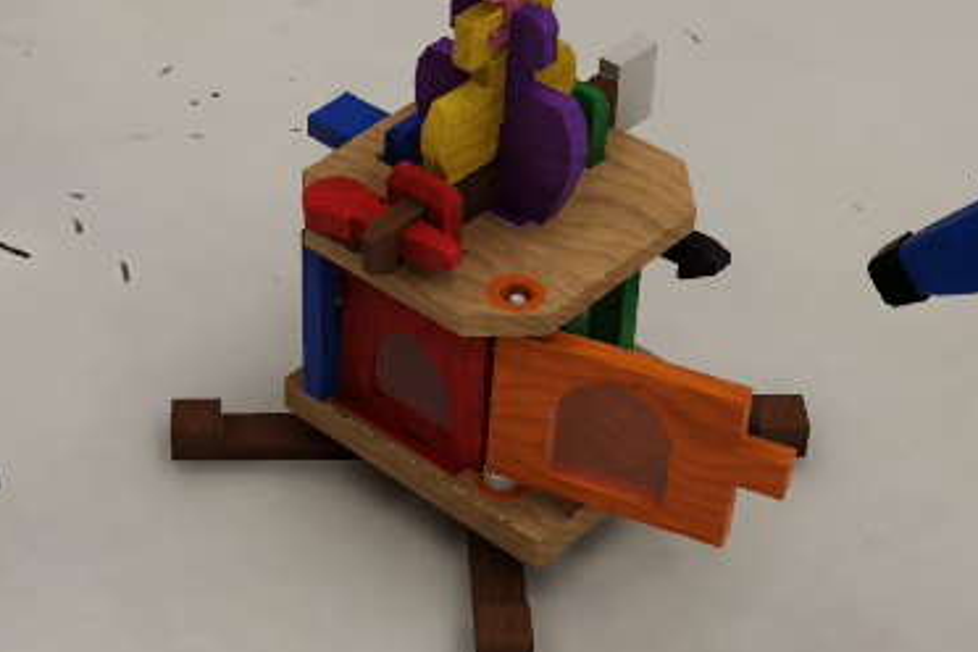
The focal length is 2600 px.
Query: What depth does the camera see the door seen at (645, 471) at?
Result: ~66 cm
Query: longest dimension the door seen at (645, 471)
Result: ~8 cm
